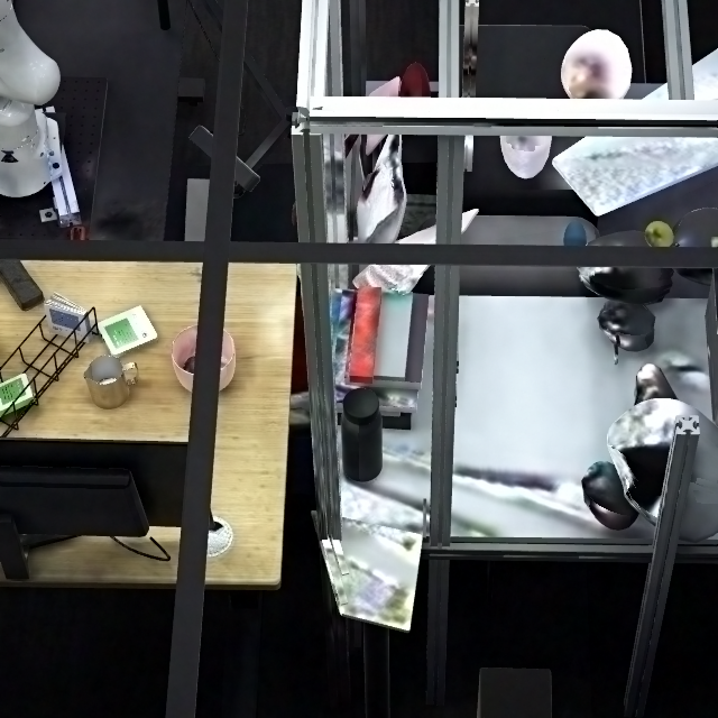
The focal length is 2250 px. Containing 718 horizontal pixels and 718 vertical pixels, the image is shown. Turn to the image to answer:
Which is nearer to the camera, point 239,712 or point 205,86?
point 239,712

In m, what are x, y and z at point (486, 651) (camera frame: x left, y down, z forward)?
(-0.281, 0.646, 4.969)

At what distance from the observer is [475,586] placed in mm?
5063

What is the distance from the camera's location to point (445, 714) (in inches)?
192.25

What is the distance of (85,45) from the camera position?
16.598 ft

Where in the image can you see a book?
(366, 323)

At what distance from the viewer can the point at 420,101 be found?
10.900 feet

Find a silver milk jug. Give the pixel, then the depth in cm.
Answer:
[109, 386], 438.4 cm

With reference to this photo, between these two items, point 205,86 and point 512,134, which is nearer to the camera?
point 512,134

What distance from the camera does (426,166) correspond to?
482.8 cm

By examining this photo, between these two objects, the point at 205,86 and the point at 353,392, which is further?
the point at 205,86

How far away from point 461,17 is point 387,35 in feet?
1.861

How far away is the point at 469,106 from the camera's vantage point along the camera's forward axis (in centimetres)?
331.8

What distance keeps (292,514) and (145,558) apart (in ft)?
2.938

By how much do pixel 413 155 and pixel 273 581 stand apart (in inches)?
42.42

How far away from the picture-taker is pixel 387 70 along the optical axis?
5961mm

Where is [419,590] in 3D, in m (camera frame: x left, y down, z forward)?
(-0.135, 0.521, 5.059)

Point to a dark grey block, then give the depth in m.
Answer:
[8,275], 4.599 m

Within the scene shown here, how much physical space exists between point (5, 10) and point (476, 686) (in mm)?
1778

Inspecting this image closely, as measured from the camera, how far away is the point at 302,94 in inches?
131.24

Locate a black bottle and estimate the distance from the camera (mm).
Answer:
(357, 458), 4324 mm
